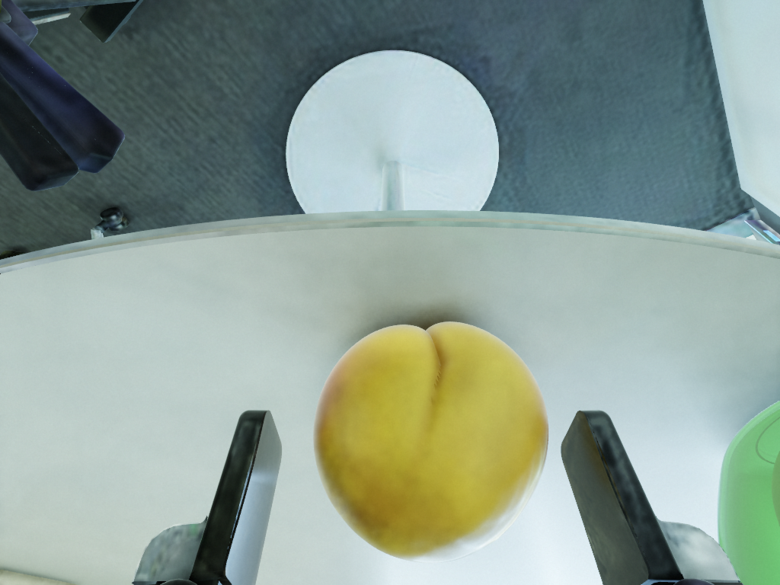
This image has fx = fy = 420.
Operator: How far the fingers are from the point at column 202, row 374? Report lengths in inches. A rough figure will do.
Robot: Roughly 3 inches.
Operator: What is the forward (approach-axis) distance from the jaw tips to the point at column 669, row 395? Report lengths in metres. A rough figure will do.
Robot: Something like 0.02 metres.
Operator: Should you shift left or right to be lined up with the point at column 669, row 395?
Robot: From what I can see, right.
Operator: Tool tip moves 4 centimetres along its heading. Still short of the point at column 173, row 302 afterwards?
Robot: no
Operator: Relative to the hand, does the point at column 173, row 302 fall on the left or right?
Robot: Hmm, left.
